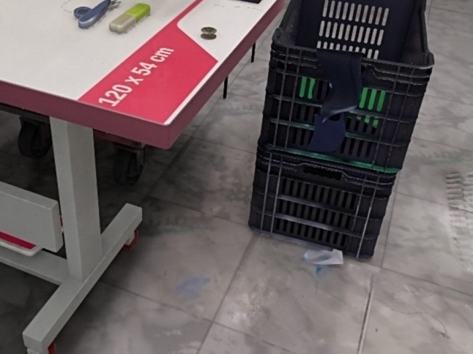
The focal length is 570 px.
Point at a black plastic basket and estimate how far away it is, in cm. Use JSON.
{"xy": [282, 118], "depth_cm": 143.6}
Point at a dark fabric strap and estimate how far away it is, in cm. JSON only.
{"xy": [346, 93], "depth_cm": 129.9}
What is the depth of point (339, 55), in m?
1.276
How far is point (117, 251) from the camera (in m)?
1.458
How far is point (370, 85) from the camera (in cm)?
131.2
